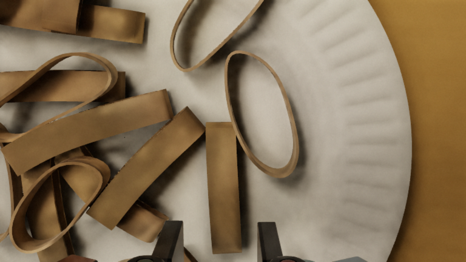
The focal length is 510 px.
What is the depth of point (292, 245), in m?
0.23
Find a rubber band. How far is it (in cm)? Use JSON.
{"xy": [39, 151], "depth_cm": 20.2}
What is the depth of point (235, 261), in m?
0.23
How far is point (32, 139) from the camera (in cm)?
20.1
